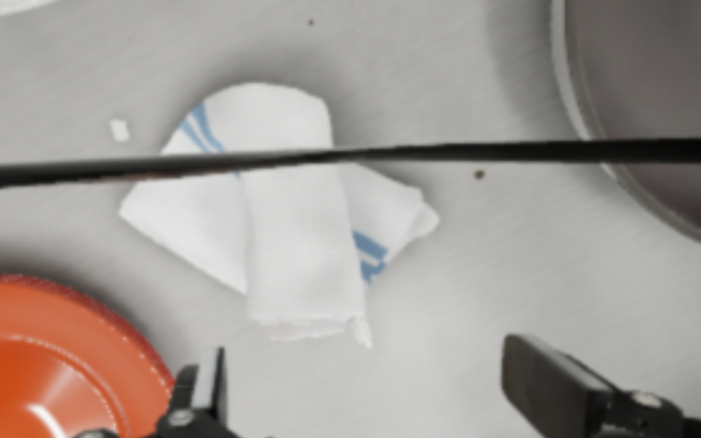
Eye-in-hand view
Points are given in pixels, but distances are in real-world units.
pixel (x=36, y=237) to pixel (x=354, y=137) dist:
23 centimeters
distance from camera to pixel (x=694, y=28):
37 centimeters
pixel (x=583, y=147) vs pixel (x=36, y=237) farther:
Pixel (x=36, y=237)
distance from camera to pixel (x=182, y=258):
32 centimeters
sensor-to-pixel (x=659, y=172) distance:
38 centimeters
